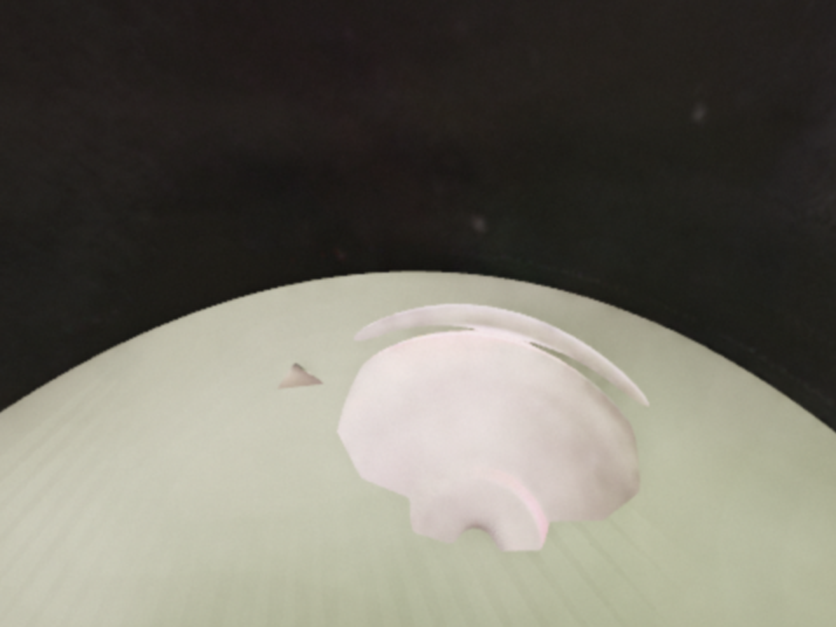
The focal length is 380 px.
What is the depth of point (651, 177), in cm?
9.0
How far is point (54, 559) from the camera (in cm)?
7.0
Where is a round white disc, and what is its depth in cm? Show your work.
Position in the image: (456, 395)
Opposite edges: (343, 405), (637, 451)
Apparent size = sqrt((637 - 343)^2 + (451 - 405)^2) = 298 px
Real size ≈ 6.5 cm
Distance = focal length * real size / apparent size = 380 * 6.5 / 298 = 8.3 cm
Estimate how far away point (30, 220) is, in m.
0.078
